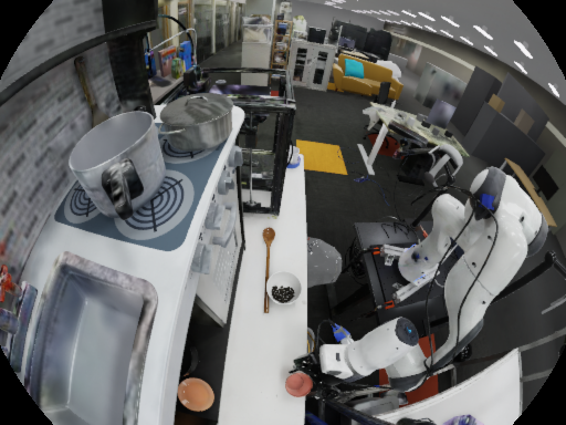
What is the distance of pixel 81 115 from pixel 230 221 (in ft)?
1.157

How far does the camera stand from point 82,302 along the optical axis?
0.595 ft

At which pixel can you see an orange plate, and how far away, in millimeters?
[203, 396], 401 millimeters

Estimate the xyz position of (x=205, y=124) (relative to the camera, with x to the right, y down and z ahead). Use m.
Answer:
(-0.109, -0.123, 0.270)

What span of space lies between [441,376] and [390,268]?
4.885ft

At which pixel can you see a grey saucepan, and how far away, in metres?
[121, 169], 0.158 metres

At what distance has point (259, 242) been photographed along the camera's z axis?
0.813 metres

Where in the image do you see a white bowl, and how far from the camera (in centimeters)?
(287, 279), 72.1 centimeters

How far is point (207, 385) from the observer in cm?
41.9

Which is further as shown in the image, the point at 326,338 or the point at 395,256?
the point at 326,338

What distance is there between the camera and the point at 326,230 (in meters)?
1.950

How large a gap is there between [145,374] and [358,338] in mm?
1637

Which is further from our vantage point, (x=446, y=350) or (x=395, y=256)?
(x=395, y=256)

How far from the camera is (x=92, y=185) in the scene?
0.168m

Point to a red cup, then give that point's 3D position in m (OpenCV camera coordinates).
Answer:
[302, 387], at (0.058, 0.526, 0.495)

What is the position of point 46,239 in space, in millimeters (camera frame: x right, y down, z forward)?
(-348, 40, 177)

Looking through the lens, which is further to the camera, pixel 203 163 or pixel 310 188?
pixel 310 188

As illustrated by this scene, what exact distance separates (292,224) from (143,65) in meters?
0.749

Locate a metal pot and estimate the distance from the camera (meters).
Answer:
[199,138], 0.284 meters

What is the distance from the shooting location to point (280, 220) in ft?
2.909

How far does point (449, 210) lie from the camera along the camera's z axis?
54.0cm

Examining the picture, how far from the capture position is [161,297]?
17.5 cm

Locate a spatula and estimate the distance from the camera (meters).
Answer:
(101,118), 0.275 meters
